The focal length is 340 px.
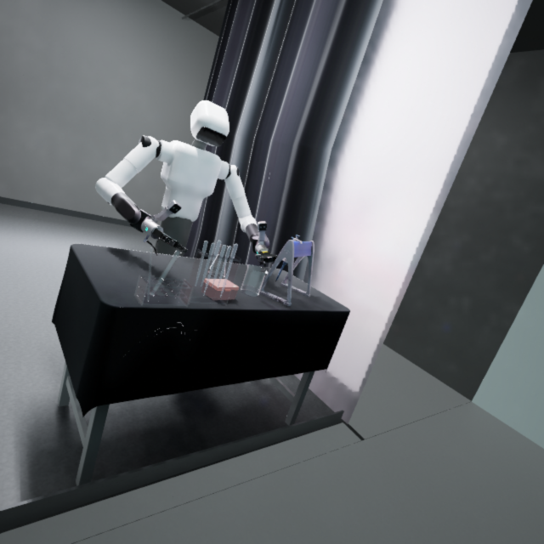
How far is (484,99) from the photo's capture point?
1687 millimetres

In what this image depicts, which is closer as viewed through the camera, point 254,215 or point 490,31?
point 490,31

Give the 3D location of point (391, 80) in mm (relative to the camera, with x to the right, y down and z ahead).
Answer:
(731, -1174, 2091)

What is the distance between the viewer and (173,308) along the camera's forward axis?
1.104 m

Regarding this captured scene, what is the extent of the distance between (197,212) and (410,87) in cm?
143.6

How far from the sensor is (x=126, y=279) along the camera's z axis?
3.966ft

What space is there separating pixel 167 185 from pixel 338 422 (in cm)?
171.0

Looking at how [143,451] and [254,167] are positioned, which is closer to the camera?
[143,451]

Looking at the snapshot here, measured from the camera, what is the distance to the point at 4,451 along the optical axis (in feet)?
4.112

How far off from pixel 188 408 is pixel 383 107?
2.093 meters

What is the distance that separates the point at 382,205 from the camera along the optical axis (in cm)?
205.6

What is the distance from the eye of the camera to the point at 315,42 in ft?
8.109

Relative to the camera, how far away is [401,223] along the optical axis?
1.955 meters

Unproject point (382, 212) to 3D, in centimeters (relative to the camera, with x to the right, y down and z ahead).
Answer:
(66.3, -36.1, 205.6)

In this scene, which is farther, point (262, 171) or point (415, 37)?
point (262, 171)

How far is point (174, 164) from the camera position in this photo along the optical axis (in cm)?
170.4

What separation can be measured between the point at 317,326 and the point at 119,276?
2.934ft
